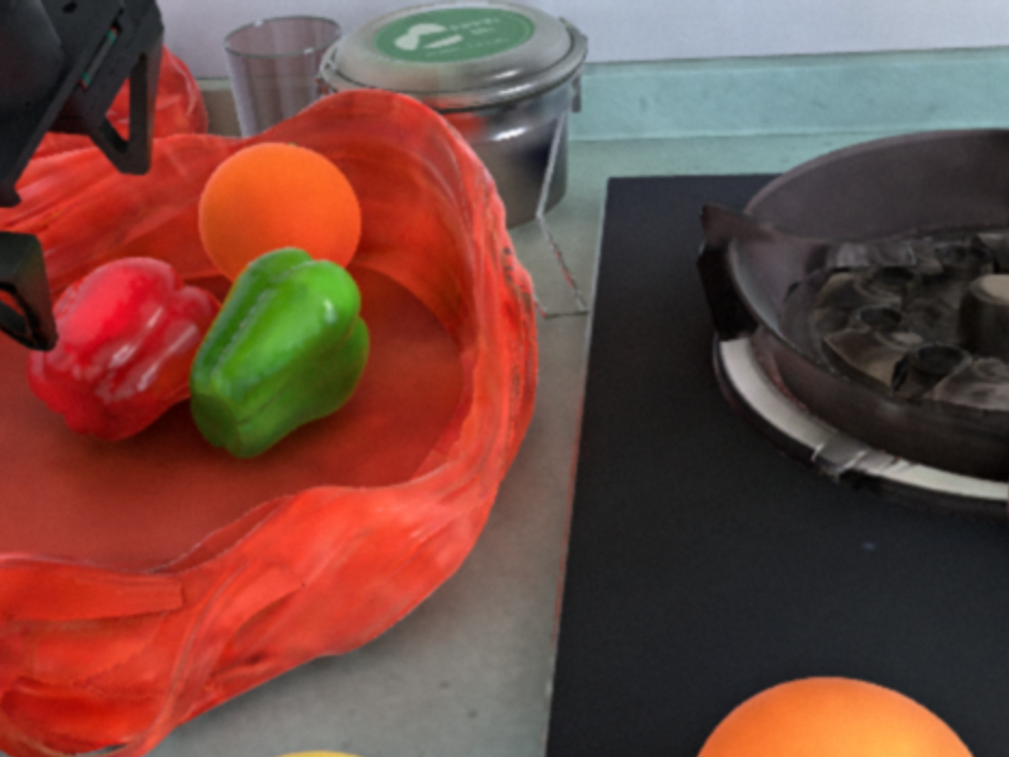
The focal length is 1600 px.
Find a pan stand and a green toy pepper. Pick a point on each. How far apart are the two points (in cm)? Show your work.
Pan stand: pixel (882, 174), depth ≈ 72.4 cm
Green toy pepper: pixel (318, 344), depth ≈ 64.4 cm
Offset across the image ≈ 26.4 cm
Depth offset = 72.4 − 64.4 = 8.0 cm
Straight-line distance = √(offset across the image² + depth offset²) = √(26.4² + 8.0²) = 27.6 cm
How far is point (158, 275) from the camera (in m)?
0.689
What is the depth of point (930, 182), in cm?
72.8
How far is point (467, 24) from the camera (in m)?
0.843
